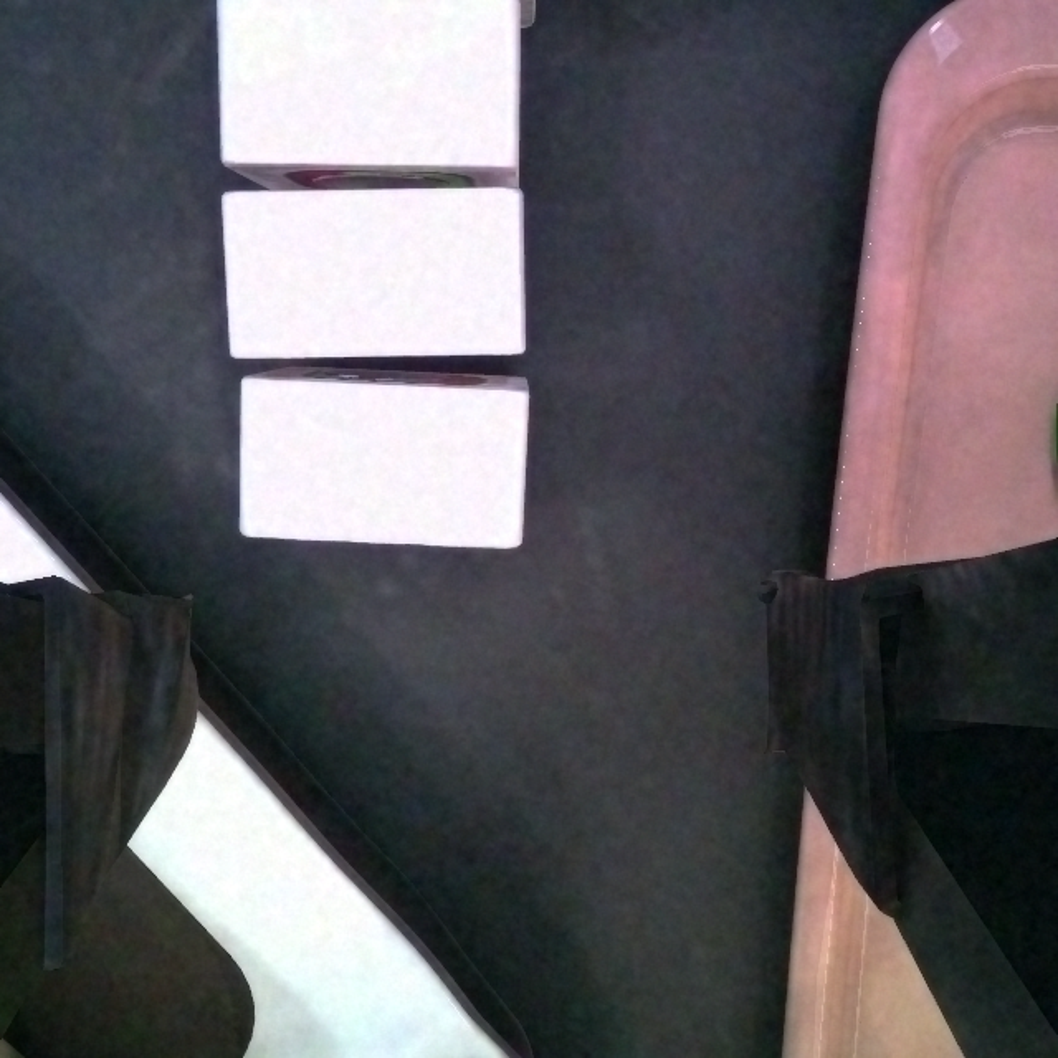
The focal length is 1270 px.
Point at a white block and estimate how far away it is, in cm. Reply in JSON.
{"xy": [334, 253], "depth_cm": 15.5}
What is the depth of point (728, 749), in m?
0.207
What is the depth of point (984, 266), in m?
0.192
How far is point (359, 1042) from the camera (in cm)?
17.8
